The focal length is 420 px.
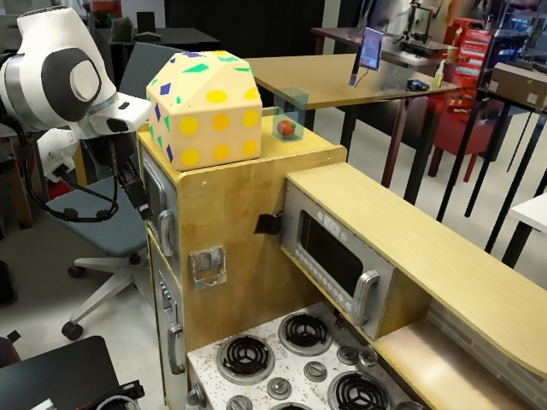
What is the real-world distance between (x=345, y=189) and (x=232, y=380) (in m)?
0.48

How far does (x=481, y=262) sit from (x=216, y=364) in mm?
601

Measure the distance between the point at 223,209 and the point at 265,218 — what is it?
10.6cm

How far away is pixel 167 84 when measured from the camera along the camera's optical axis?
79.0 cm

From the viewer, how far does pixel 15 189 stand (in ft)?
7.03

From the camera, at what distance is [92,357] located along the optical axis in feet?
2.56

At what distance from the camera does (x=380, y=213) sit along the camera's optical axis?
0.75 metres

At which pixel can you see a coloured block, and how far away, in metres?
[183,124], 0.742 metres

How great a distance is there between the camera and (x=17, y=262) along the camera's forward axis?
2.03m

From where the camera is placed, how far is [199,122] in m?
0.76

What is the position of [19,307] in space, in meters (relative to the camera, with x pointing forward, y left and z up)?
(1.795, 1.086, -0.436)

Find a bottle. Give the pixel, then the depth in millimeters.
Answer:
(437, 79), 1753 millimeters

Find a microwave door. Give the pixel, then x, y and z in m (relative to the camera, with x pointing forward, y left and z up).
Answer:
(319, 229), at (0.816, -0.089, -0.047)

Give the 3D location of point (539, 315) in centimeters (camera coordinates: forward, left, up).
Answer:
(55.5, -35.2, -14.6)

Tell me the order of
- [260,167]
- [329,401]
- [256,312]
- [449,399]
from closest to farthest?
[449,399]
[260,167]
[329,401]
[256,312]

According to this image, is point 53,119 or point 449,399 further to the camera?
point 449,399

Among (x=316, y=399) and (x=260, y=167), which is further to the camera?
(x=316, y=399)

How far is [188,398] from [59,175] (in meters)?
0.58

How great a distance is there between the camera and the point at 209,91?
0.76m

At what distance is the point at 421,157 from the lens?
2010 millimetres
